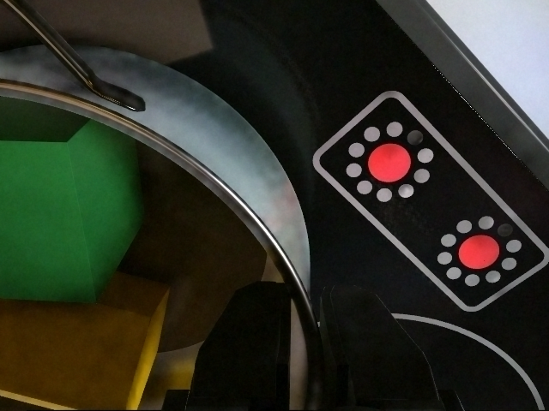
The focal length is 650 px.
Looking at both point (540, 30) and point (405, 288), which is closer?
point (540, 30)

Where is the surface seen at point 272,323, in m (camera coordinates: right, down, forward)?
(0.000, 0.023, 0.124)

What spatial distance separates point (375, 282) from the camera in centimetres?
18.3

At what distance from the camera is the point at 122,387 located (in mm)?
155

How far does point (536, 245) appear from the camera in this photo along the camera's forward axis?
0.174m

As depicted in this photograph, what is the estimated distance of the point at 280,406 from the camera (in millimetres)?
112

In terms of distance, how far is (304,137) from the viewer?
0.164m

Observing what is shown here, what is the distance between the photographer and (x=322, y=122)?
0.162 meters

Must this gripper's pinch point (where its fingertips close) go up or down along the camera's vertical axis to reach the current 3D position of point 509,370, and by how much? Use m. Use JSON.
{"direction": "down", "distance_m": 0.022}

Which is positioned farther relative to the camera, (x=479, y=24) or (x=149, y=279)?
(x=149, y=279)

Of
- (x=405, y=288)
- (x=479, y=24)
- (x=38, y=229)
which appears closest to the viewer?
(x=38, y=229)

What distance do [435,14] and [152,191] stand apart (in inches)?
3.27

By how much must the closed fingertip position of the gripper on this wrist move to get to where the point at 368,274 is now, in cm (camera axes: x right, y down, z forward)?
(2.0, -0.8, 3.4)

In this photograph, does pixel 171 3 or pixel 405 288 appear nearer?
pixel 171 3

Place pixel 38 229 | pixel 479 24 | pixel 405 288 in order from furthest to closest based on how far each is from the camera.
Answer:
pixel 405 288, pixel 479 24, pixel 38 229

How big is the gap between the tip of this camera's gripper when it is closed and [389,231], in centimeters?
4.2

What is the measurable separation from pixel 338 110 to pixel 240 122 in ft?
0.095

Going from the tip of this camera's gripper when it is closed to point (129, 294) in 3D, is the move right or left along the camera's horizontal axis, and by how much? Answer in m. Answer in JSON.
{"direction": "left", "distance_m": 0.044}

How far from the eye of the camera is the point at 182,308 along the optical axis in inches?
7.41

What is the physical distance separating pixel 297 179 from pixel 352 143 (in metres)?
0.018

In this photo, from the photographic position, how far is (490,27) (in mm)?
153

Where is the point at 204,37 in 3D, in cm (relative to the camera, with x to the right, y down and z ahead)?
(-1.7, -4.0, 15.4)

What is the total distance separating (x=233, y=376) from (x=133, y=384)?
6.1cm

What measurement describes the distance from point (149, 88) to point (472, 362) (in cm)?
12.8

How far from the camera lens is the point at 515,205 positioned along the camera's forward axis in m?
0.169

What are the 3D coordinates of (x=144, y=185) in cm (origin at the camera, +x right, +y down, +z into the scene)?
(-3.4, -0.5, 17.0)
